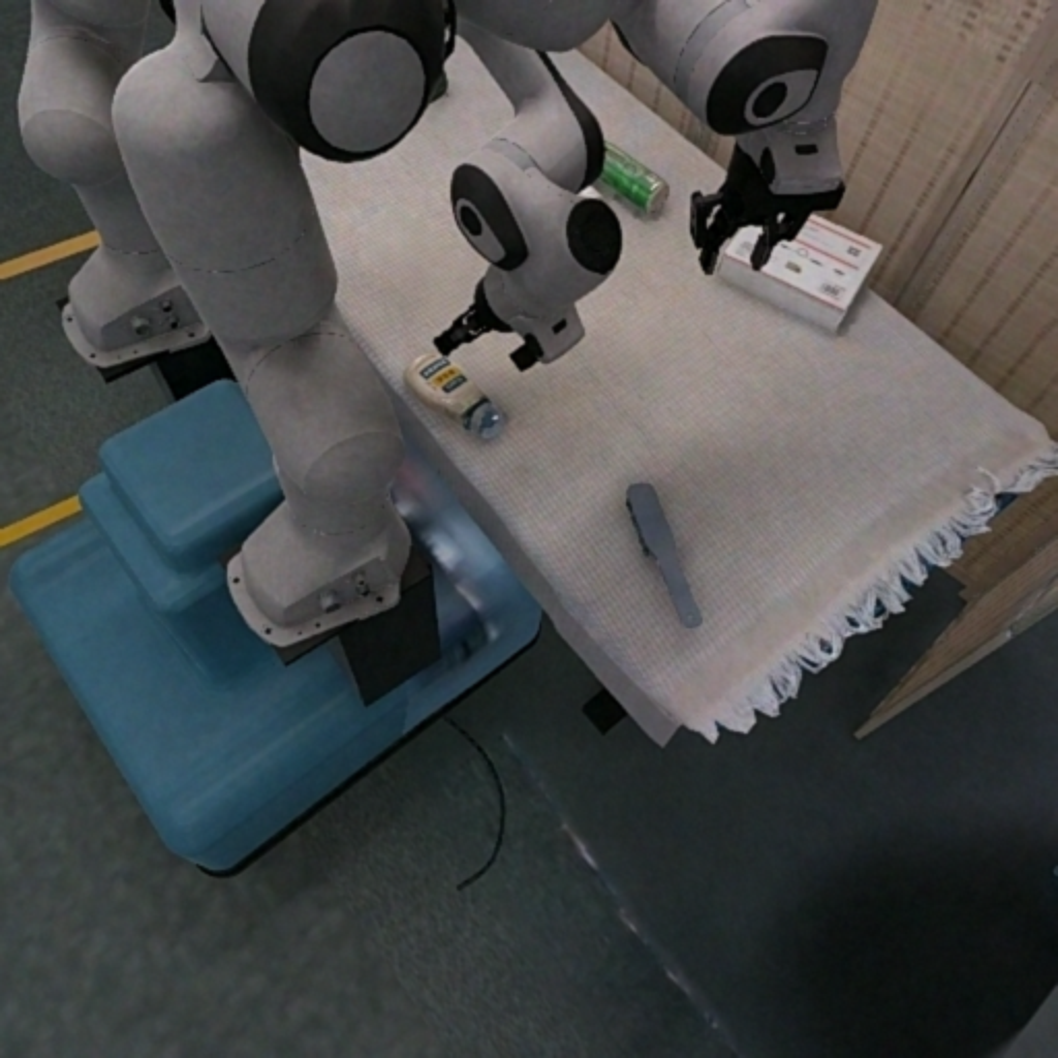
Q: The cream mayonnaise bottle at (449, 393) less wide than 4 cm?
A: no
Q: Which is nearer to us in this shot, the cream mayonnaise bottle at (449, 393) or the green can?
A: cream mayonnaise bottle
Q: Judging from the image, how far is the cream mayonnaise bottle at (449, 393) from the green can at (654, 187), in cm?
A: 51.3
